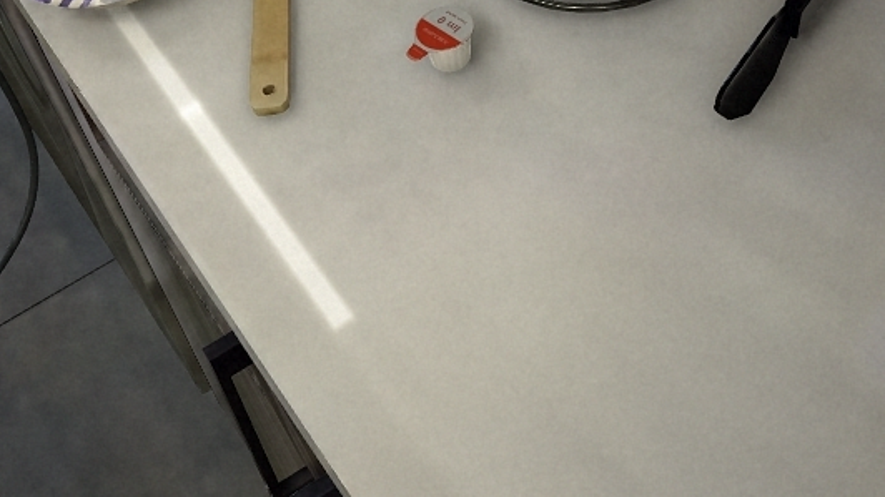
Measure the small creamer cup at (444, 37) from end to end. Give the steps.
True span ≈ 3.9 cm
Endpoints: (434, 66), (455, 6)
Apparent span = √((455 - 434)² + (66 - 6)²) = 64 px
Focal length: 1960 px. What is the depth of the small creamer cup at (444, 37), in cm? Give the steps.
Distance = focal length · true span / apparent span = 1960 · 3.9 / 64 = 119.4 cm
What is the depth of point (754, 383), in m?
1.036
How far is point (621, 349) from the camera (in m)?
1.064
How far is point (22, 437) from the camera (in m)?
2.142
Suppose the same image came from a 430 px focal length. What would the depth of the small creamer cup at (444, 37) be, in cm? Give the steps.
Distance = focal length · true span / apparent span = 430 · 3.9 / 64 = 26.2 cm
